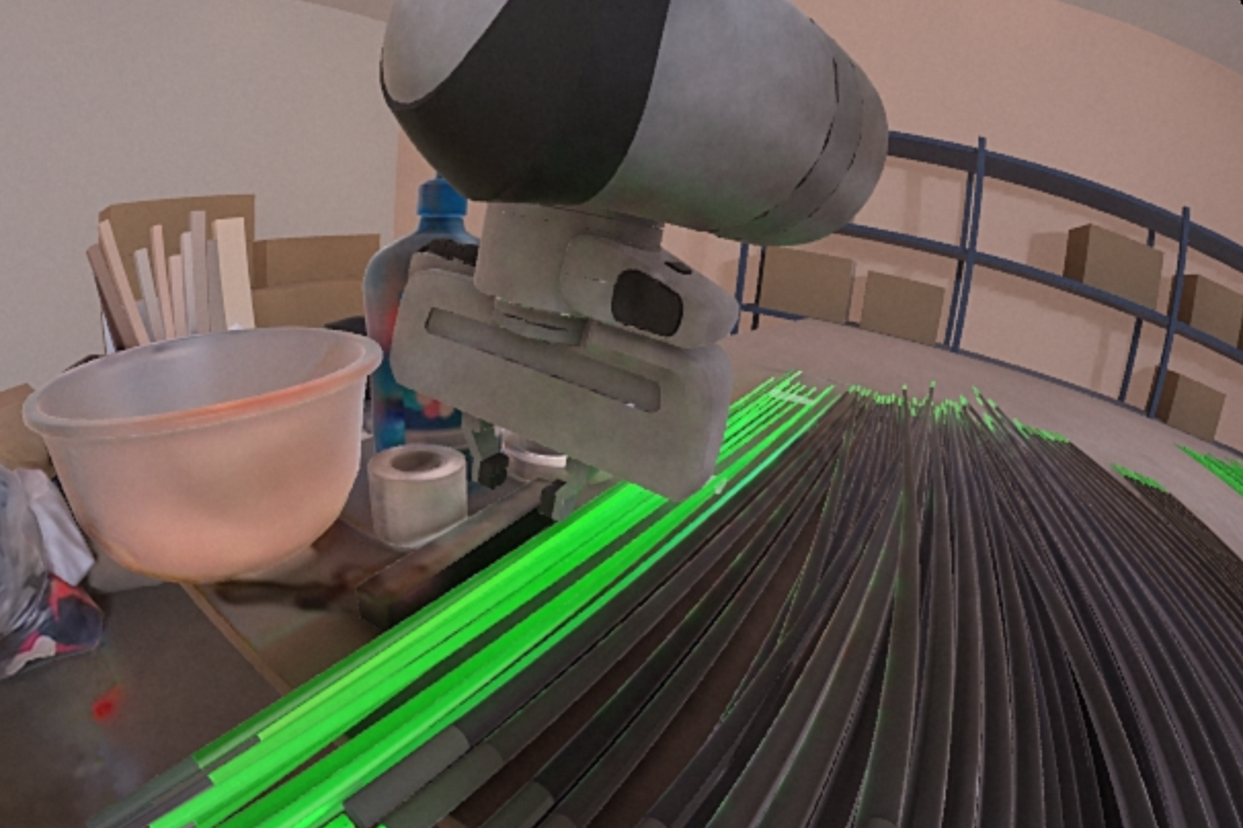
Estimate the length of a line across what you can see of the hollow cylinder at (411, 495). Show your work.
Physical size ≈ 5.9 cm
Edge pixels: (371, 498), (465, 492)
Size in pixels = sqrt((465 - 371)^2 + (498 - 492)^2) = 94 px
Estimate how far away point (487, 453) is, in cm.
32.7
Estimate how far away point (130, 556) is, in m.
0.23
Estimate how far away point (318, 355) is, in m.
0.39
